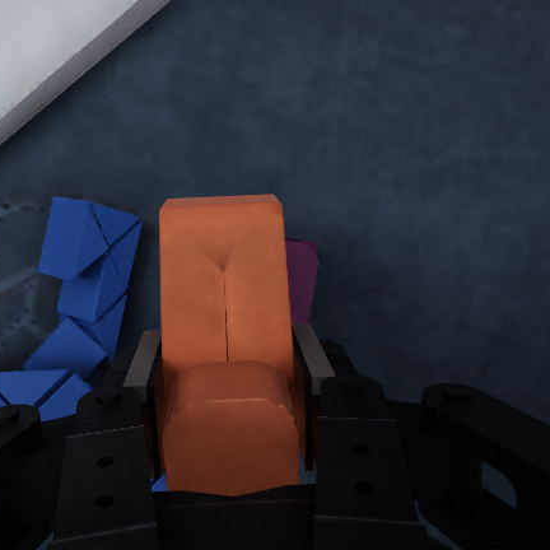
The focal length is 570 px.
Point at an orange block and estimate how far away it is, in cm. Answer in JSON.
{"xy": [210, 409], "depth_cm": 11.5}
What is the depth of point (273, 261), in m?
0.139
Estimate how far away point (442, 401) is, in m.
0.104
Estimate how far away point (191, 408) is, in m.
0.115
